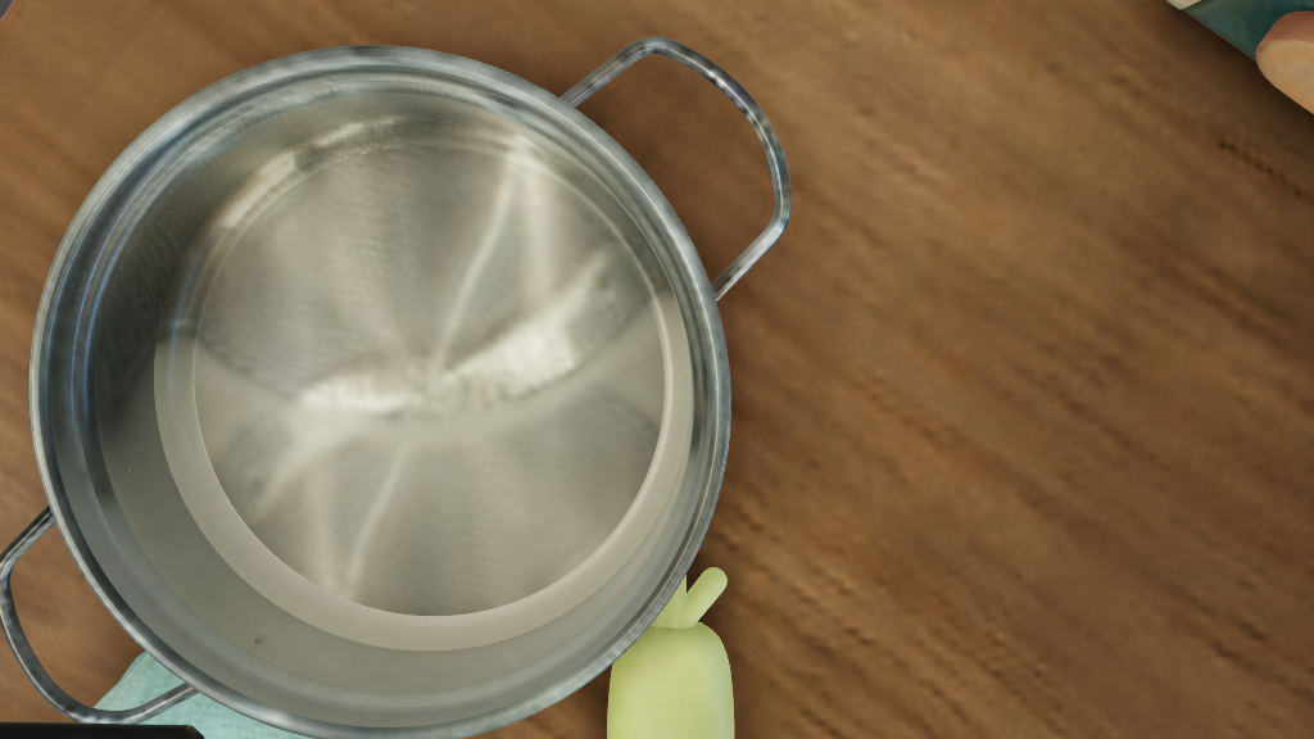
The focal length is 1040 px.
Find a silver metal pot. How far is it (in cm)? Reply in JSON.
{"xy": [389, 385], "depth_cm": 17.6}
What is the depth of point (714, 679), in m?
0.166
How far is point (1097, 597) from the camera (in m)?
0.178
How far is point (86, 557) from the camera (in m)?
0.148
